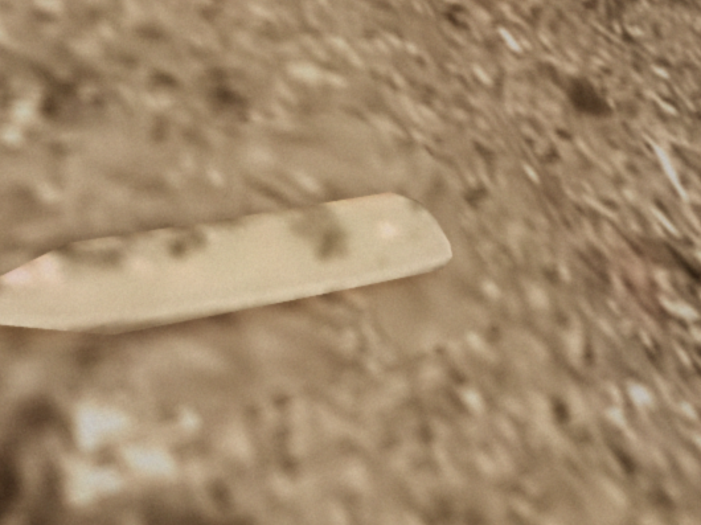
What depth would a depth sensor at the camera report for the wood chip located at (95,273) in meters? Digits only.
0.135
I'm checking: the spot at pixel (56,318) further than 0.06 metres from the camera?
Yes
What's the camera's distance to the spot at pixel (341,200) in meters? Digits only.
0.172
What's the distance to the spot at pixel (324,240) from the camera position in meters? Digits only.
0.161
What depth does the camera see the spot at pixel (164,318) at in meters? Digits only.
0.138
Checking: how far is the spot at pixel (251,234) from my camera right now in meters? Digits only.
0.154
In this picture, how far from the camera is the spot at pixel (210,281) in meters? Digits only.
0.144
